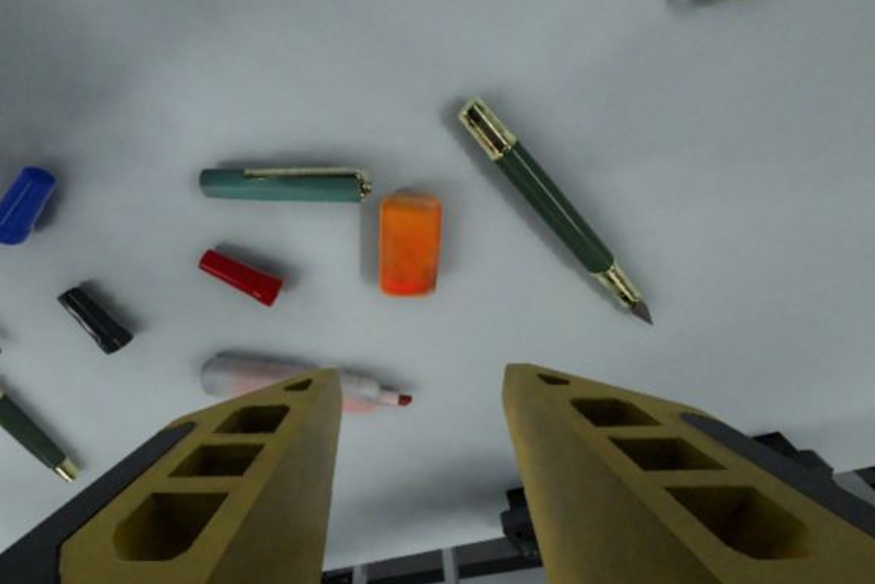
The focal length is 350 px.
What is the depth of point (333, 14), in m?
0.11
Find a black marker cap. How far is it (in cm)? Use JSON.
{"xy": [81, 307], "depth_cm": 16.4}
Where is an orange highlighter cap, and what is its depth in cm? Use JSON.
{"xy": [418, 213], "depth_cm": 13.0}
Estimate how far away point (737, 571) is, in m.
0.03
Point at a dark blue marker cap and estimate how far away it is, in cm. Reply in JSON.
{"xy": [8, 210], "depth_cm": 13.5}
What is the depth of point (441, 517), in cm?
29.7
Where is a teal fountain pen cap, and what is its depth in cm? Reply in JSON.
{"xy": [242, 181], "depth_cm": 12.8}
